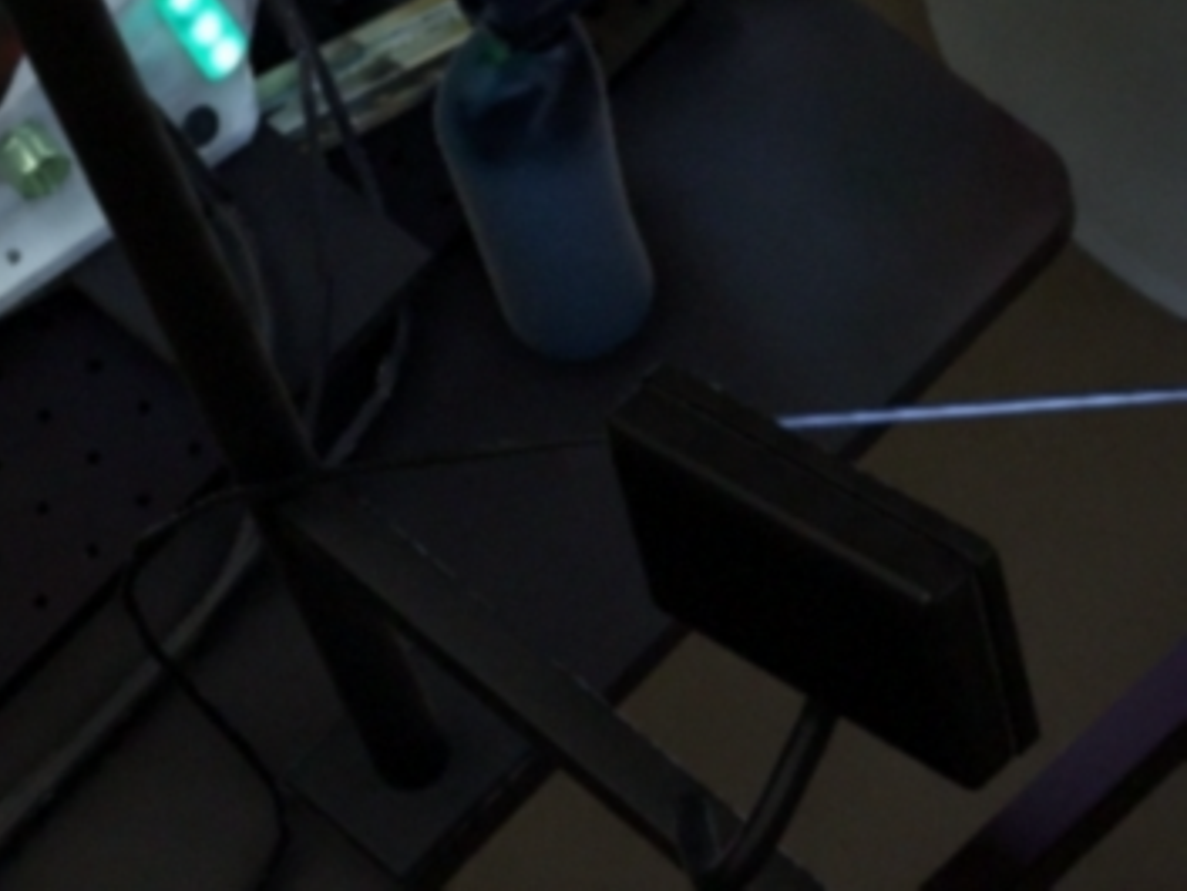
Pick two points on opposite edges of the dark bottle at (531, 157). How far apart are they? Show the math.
True size ≈ 5.7 cm
Edge pixels: (451, 173), (614, 142)
Size in pixels = √((614 − 451)² + (173 − 142)²) = 166 px
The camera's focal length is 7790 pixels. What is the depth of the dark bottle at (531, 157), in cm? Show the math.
Distance = focal length × true size / size in pixels = 7790 × 5.7 / 166 = 267.5 cm
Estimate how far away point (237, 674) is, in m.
2.690
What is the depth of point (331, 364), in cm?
269.5
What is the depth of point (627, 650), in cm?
266.1
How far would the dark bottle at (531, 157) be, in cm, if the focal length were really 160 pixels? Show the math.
Distance = focal length × true size / size in pixels = 160 × 5.7 / 166 = 5.5 cm
